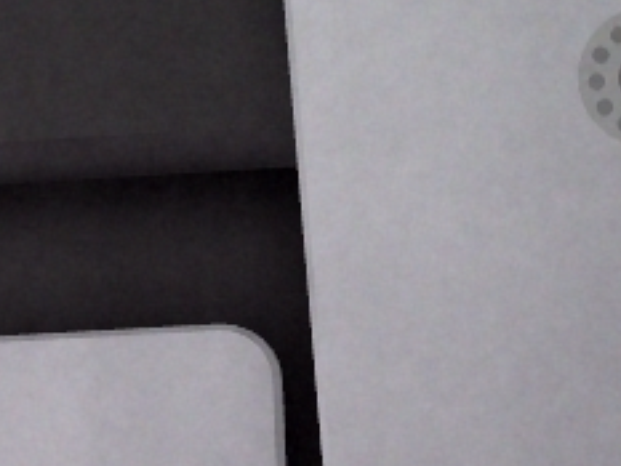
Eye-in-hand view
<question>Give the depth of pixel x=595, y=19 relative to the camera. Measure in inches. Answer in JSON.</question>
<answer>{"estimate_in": 5.2}</answer>
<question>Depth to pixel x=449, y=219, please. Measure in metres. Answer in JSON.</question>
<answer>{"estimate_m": 0.134}</answer>
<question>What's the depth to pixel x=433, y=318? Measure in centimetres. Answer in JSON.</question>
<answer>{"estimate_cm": 13.4}</answer>
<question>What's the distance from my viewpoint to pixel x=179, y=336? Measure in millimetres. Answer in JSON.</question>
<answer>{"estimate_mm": 157}</answer>
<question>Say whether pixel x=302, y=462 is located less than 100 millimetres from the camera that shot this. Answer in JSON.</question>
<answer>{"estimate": false}</answer>
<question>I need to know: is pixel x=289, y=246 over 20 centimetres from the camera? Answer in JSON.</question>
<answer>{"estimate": false}</answer>
